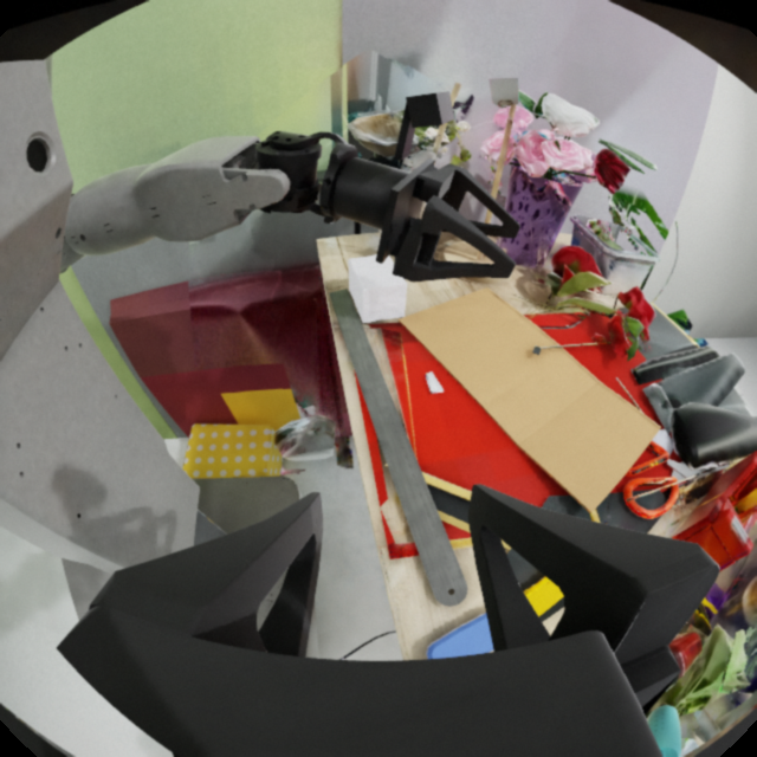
* **lateral correction for the steel ruler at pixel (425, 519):** Right by 34 millimeters.
* **Wrist camera up/down from the gripper axis toward the steel ruler:** Down.
* **TCP advance needed to reach the steel ruler:** 143 millimeters.
* **lateral correction for the spot at pixel (371, 196):** Left.
* **fingertip line-up move for the spot at pixel (63, 154):** Left by 224 millimeters / up by 182 millimeters.
